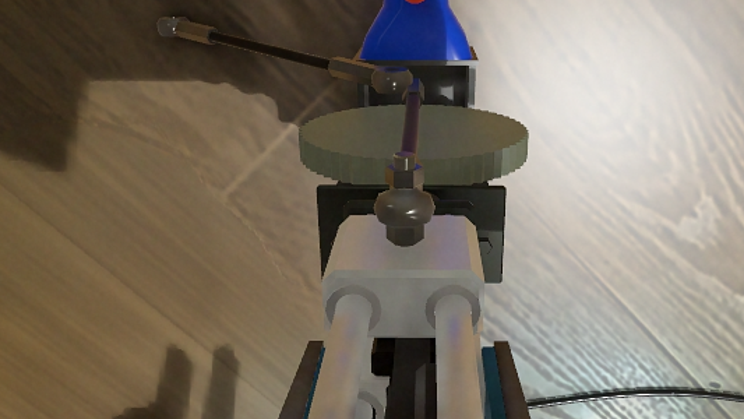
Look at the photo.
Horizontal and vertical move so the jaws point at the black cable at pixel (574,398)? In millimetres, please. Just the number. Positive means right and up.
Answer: [+92, -149]
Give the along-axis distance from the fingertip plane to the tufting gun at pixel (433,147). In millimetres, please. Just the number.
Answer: 87
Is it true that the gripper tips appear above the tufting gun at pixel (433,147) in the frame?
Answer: no
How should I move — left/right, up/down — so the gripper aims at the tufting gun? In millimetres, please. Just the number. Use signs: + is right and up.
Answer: [+7, +35]
